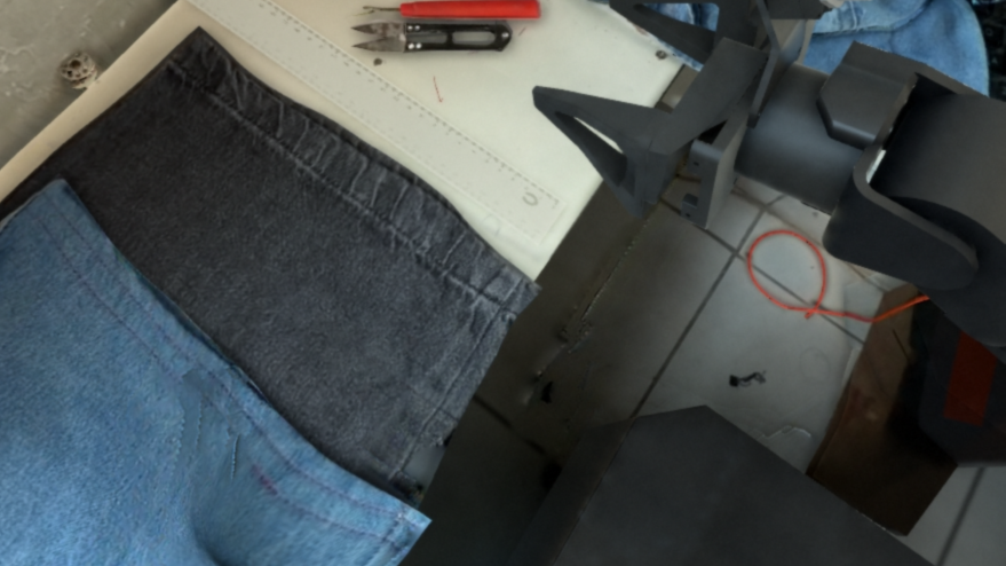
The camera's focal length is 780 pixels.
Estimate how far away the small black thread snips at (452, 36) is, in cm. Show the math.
Real span ≈ 9.0 cm
Edge pixels: (375, 36), (511, 36)
Span in the image = 511 - 375 = 136 px
Distance from the camera = focal length * real span / span in the image = 780 * 9.0 / 136 = 51.6 cm
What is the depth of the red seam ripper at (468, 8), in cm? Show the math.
Real span ≈ 11.8 cm
Edge pixels: (364, 8), (541, 8)
Span in the image = 541 - 364 = 177 px
Distance from the camera = focal length * real span / span in the image = 780 * 11.8 / 177 = 52.0 cm
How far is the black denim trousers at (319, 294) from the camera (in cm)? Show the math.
Real span ≈ 28.2 cm
Edge pixels: (59, 147), (479, 384)
Span in the image = sqrt((479 - 59)^2 + (384 - 147)^2) = 482 px
Distance from the camera = focal length * real span / span in the image = 780 * 28.2 / 482 = 45.6 cm
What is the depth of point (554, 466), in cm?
112.6
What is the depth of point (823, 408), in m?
1.19
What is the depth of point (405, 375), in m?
0.43
